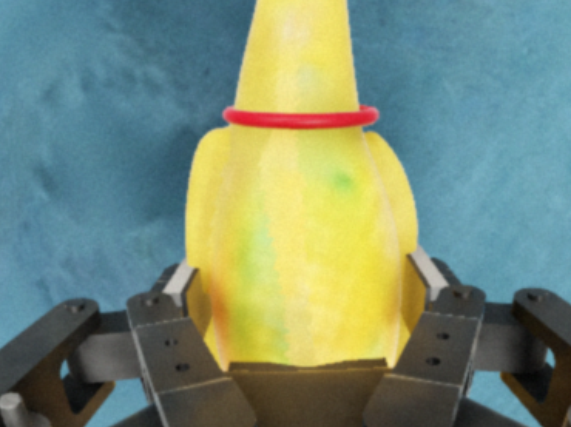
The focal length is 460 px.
From the viewpoint of this photo, point (x=405, y=352) is 8 centimetres away.
Point (x=505, y=321) lies at roughly 10 centimetres from the camera.
From where the picture was taken, point (x=394, y=50) is about 20 centimetres away.
The segment joining point (x=30, y=34) and point (x=557, y=393) has a length of 26 centimetres.
